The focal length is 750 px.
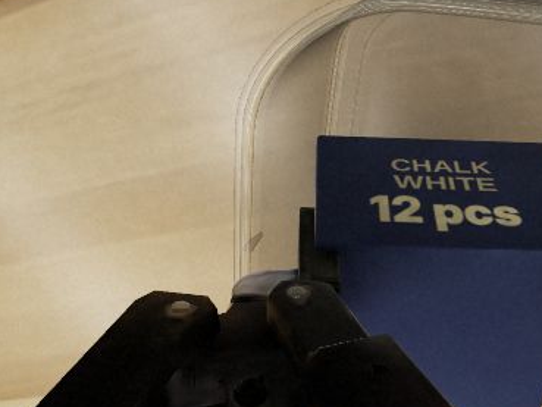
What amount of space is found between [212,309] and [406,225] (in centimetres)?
4.7

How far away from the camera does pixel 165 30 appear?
22.8 cm

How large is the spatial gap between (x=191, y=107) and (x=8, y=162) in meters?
0.08

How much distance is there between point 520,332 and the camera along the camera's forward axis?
6.05 inches

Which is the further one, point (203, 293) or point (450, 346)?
point (203, 293)

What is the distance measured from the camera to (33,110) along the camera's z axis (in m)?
0.26

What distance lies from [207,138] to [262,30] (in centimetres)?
4.6

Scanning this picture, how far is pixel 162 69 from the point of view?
237 mm

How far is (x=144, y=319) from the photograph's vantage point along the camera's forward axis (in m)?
0.11

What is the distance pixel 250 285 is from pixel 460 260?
4.1 centimetres

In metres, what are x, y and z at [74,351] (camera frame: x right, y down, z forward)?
(-0.086, 0.065, 0.339)

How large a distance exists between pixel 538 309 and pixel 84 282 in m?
0.21

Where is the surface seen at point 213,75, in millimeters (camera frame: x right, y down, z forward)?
(-18, -40, 234)

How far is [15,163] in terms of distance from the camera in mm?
277

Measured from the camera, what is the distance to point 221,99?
0.24 meters

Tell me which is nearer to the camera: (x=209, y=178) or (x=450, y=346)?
(x=450, y=346)

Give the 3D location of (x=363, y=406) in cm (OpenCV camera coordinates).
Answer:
(1.1, 2.3, 8.6)

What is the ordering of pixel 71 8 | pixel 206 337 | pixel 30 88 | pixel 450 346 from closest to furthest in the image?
pixel 206 337
pixel 450 346
pixel 71 8
pixel 30 88

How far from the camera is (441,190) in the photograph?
15.3 centimetres

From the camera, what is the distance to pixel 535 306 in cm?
14.8

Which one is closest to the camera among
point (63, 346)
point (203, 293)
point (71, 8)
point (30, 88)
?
point (71, 8)

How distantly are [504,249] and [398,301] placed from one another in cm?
2.4

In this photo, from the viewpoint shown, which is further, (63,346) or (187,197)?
(63,346)
